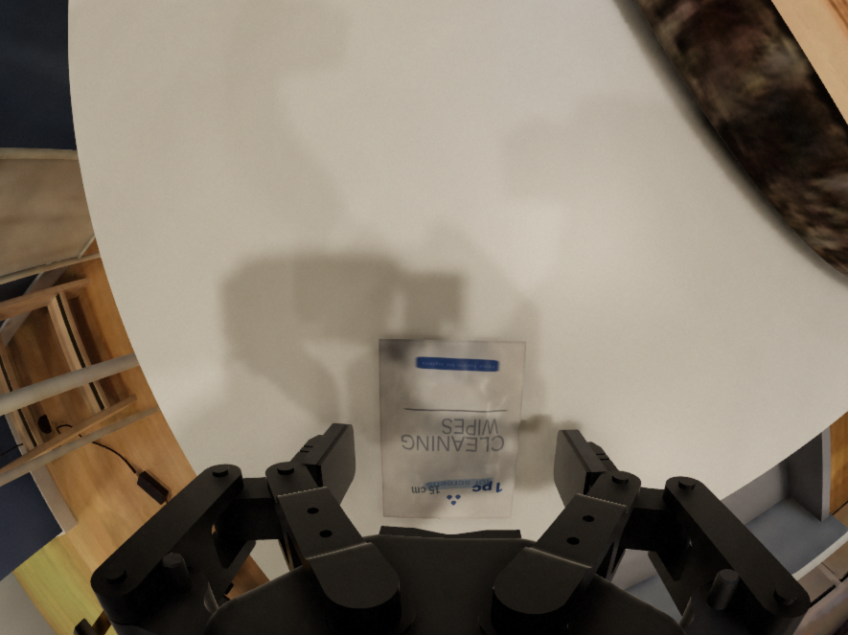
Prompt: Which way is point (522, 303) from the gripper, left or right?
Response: right

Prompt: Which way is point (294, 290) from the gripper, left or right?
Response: left

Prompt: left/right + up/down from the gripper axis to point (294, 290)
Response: left: 0.06 m, then up: 0.06 m

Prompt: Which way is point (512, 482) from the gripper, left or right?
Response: right

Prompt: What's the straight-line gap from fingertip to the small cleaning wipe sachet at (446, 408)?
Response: 0.02 m

